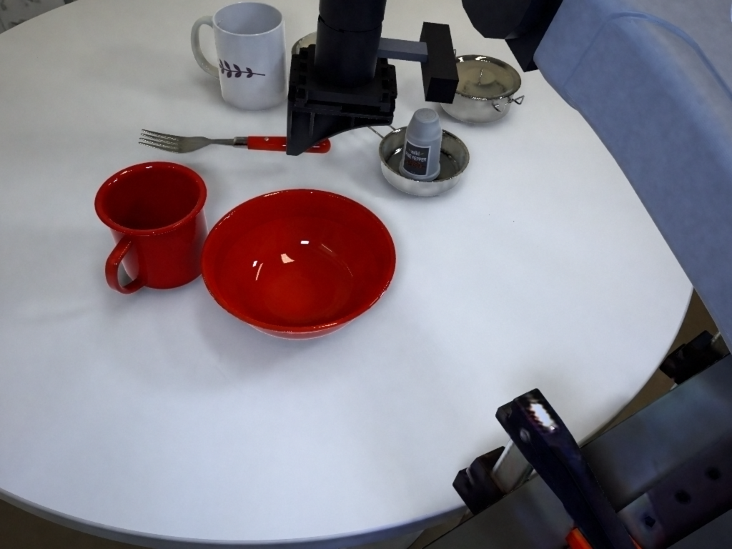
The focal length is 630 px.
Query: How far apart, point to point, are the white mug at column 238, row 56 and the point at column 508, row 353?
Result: 44.2 cm.
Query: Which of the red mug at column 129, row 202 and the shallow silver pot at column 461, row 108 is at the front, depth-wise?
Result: The red mug.
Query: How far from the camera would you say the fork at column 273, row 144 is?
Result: 65.0 cm.
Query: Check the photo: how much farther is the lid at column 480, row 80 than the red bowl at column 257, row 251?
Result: 16.8 cm.
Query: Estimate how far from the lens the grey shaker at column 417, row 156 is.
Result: 66.0 cm.
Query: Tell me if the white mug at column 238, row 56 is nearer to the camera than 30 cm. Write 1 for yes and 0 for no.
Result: 0
